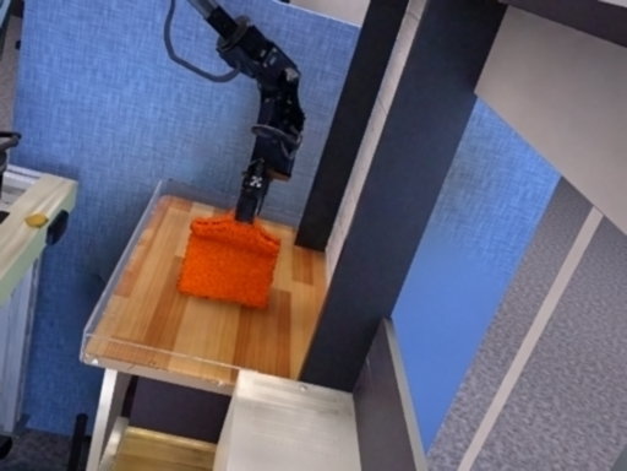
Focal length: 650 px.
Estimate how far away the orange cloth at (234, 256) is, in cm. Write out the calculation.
True size ~ 10.1 cm
Edges: (187, 245), (274, 265)
Size in the image = sqrt((274 - 187)**2 + (265 - 245)**2) = 89 px
Distance from the camera = focal length * true size / size in the image = 650 * 10.1 / 89 = 73.8 cm
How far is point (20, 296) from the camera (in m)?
0.942
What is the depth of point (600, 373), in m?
1.991
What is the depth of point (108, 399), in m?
0.637
